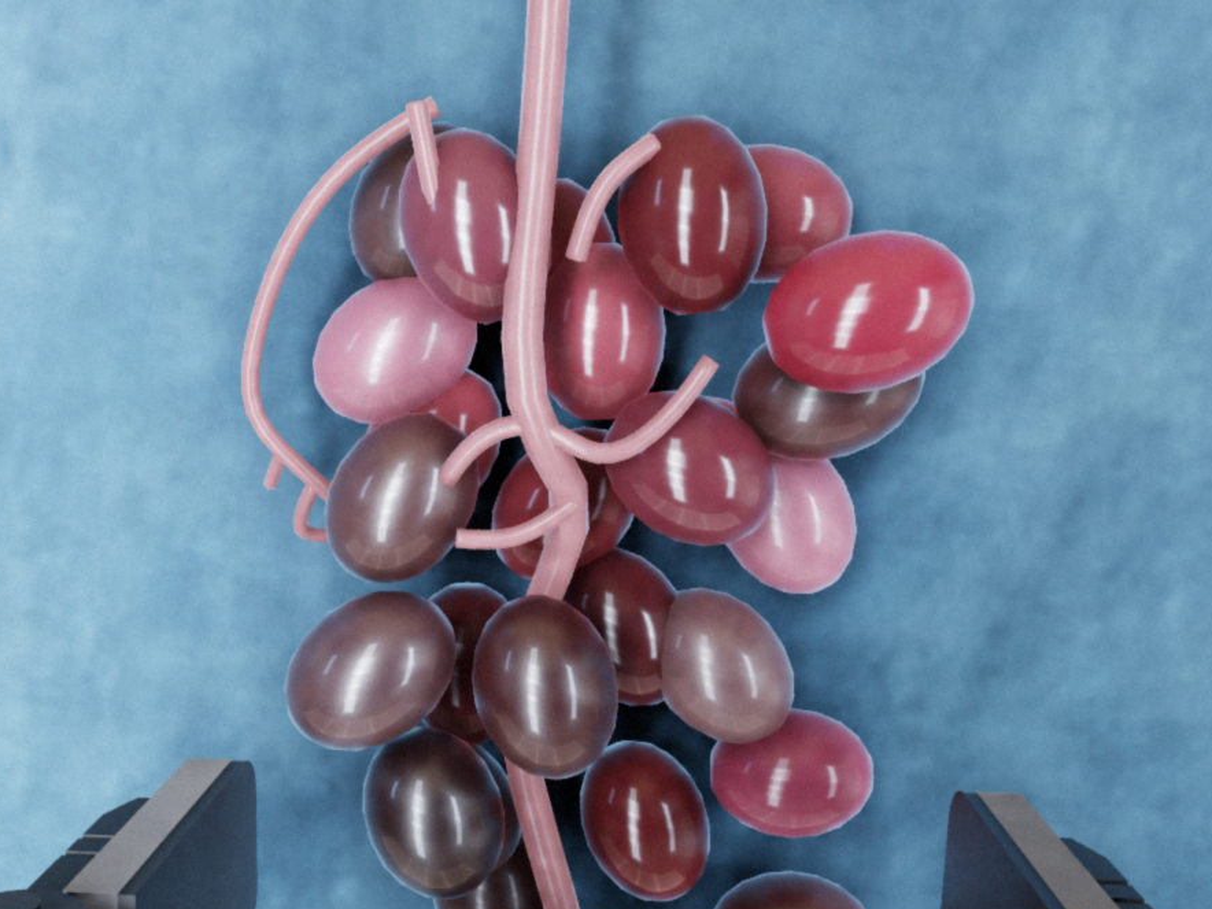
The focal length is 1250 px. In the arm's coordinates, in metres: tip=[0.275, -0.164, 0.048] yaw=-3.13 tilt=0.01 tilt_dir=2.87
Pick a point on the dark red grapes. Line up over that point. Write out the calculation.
Dark red grapes: pixel (697, 649)
Where the gripper would land: (598, 797)
Offset right in the image ≈ 0.011 m
Offset up in the image ≈ 0.023 m
Image right, in the arm's axes = (cos(yaw), sin(yaw)) = (cos(-3.13), sin(-3.13)) = (-1.000, -0.012)
Image up, in the arm's axes = (-sin(yaw), cos(yaw)) = (0.012, -1.000)
Move = offset right × image right + offset up × image up = 0.011 × (-1.000, -0.012) + 0.023 × (0.012, -1.000) = (-0.011, -0.023) m
Goal = tip + move = (0.275, -0.164) + (-0.011, -0.023) = (0.264, -0.187) m
Length of the move = √((-0.011)² + (-0.023)²) = 0.025 m
Lined up to begin with (within 0.02 m)? 0.025 ≥ 0.02, so no
